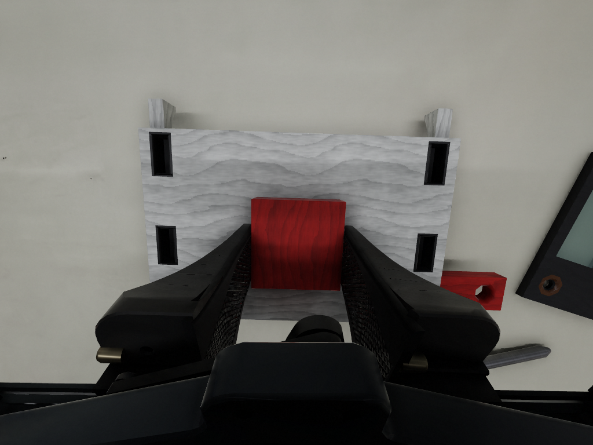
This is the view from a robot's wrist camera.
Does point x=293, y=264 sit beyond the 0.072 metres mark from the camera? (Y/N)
Y

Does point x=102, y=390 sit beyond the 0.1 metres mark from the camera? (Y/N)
N

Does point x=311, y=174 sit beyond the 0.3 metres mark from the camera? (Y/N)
N

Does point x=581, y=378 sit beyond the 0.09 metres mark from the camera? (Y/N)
Y

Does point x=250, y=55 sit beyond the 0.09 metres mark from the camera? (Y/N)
Y

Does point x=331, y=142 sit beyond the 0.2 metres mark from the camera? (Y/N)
N

